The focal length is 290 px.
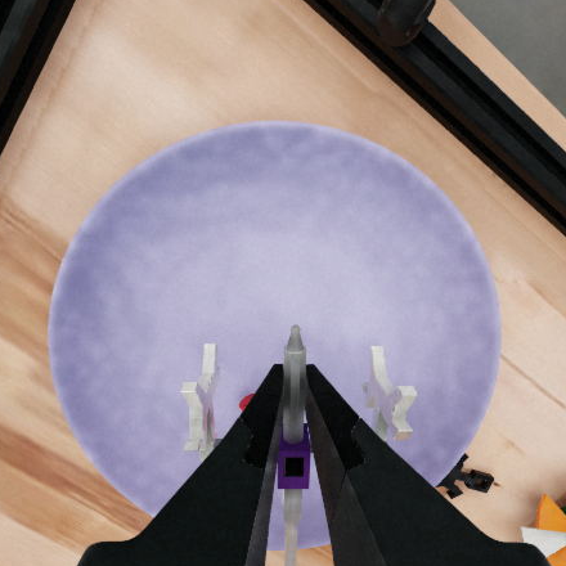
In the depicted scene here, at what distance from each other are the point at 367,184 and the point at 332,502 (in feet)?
0.490

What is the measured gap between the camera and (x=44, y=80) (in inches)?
6.96

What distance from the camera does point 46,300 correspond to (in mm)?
188

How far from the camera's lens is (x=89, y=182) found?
18.2cm

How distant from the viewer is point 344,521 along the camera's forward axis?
0.062m

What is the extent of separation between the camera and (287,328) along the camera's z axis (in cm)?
18.8

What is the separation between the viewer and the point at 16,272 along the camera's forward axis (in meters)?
0.186

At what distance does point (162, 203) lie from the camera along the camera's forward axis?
0.546 feet

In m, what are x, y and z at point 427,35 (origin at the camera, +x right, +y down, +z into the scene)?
(0.071, -0.120, 0.161)

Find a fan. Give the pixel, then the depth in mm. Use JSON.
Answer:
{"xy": [561, 528], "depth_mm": 195}

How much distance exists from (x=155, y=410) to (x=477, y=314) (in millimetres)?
213

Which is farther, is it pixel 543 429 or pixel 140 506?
pixel 543 429

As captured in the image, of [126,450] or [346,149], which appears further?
[126,450]

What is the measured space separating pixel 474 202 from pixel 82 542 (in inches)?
14.95

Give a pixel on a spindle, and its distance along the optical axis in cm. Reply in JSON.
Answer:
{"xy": [297, 432], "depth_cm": 10.7}

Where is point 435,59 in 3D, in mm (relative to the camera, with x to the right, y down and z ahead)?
(79, -112, 167)

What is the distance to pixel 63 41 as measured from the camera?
175 mm

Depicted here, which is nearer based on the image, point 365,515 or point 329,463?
point 365,515

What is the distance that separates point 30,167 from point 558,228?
12.82 inches
